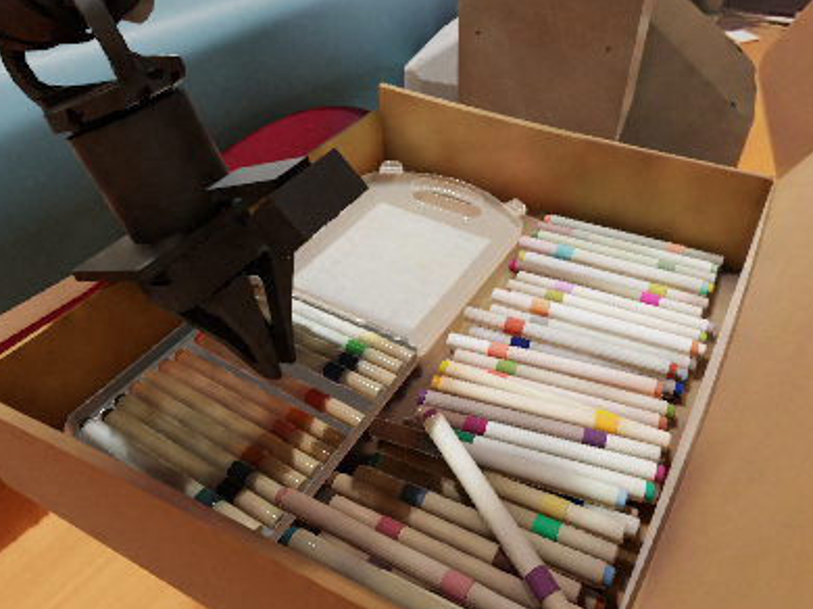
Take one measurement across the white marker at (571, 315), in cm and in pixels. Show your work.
Physical size ≈ 12.6 cm
Edges: (492, 294), (698, 350)
Apparent size = √((698 - 492)² + (350 - 294)²) = 213 px
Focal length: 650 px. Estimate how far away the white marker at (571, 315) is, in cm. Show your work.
Depth = focal length · physical size / apparent size = 650 · 12.6 / 213 = 38.5 cm
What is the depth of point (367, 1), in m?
1.00
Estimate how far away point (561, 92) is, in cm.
69.1
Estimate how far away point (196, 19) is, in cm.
86.3
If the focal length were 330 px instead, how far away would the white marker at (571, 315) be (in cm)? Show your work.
Depth = focal length · physical size / apparent size = 330 · 12.6 / 213 = 19.5 cm
